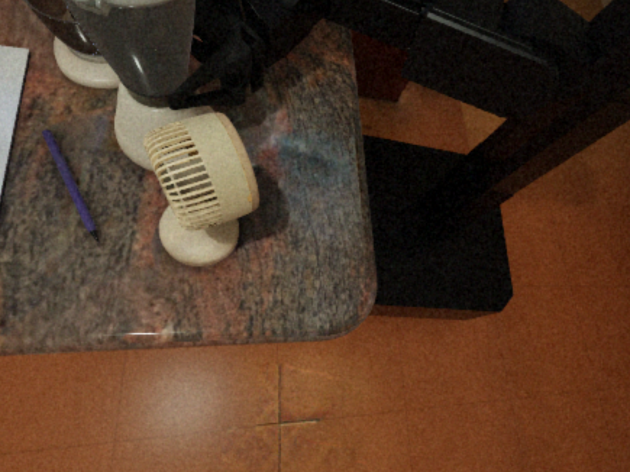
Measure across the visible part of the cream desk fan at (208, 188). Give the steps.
Actual size: about 6.3 cm
Edge pixels: (166, 196), (256, 180)
Apparent size = sqrt((256 - 166)^2 + (196 - 180)^2) = 91 px
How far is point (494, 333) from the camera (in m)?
1.471
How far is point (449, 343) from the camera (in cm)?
139.8
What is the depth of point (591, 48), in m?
0.385
